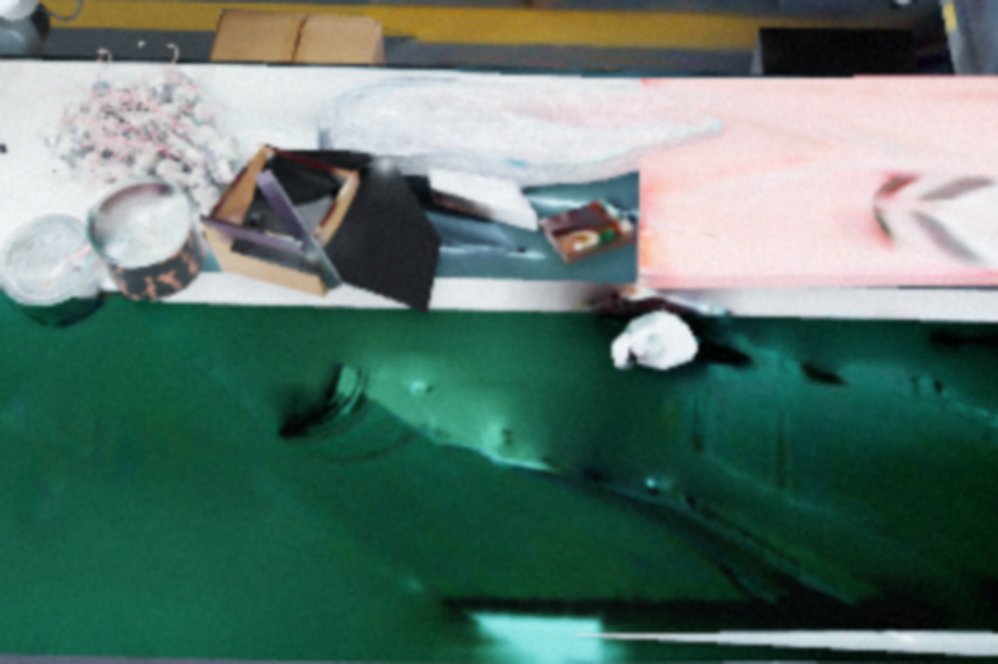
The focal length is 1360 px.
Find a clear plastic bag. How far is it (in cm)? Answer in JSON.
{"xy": [526, 126], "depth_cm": 187.3}
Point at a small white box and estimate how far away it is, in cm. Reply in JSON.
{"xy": [507, 206], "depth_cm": 182.6}
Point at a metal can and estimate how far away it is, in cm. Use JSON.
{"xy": [140, 234], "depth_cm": 174.5}
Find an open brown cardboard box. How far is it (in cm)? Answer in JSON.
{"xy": [226, 223], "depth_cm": 168.7}
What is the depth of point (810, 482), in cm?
165.4
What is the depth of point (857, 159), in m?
1.886
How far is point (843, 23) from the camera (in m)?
3.031
